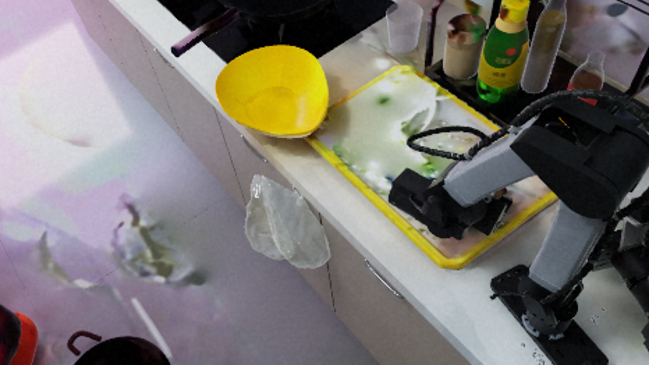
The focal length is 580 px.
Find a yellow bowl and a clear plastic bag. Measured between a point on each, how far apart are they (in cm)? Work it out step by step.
Yellow bowl: pixel (298, 87), depth ≈ 131.2 cm
Clear plastic bag: pixel (286, 222), depth ≈ 129.5 cm
Difference across the image ≈ 30.5 cm
Depth difference = 131.2 − 129.5 = 1.7 cm
Straight-line distance = √(difference across the image² + depth difference²) = √(30.5² + 1.7²) = 30.5 cm
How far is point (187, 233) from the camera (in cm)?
212.6
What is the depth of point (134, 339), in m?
1.79
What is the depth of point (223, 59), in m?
1.44
